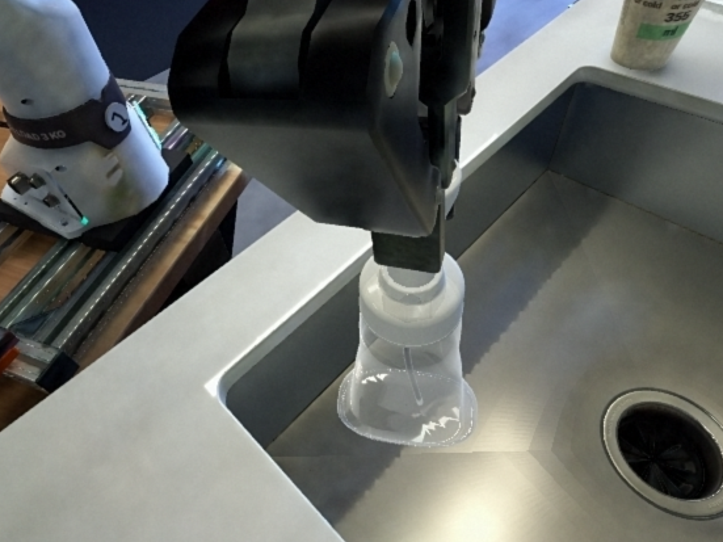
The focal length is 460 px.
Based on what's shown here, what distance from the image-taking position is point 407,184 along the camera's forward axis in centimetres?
6.9

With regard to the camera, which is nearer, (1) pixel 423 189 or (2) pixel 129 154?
(1) pixel 423 189

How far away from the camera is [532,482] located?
0.44m

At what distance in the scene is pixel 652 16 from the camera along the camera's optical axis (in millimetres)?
499

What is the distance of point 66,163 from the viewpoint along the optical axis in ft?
1.56

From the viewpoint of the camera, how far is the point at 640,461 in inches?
19.44

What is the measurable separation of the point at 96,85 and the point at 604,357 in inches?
23.84

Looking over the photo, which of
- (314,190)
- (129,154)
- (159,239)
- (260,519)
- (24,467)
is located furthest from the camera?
(159,239)

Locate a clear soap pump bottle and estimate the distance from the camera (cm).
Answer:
(381, 375), 20.4 cm

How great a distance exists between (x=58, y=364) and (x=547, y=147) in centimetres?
64.8

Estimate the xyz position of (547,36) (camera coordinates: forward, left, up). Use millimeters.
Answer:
(611, -240, 308)

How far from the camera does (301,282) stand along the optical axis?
0.38 m

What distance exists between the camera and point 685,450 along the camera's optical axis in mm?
497

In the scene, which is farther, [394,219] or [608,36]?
[608,36]

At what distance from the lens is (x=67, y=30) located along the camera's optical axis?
0.41 meters

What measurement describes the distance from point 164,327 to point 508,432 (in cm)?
33.8

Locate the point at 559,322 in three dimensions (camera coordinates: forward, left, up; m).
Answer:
(0.545, -0.221, -0.056)

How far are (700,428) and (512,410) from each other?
17.6 centimetres
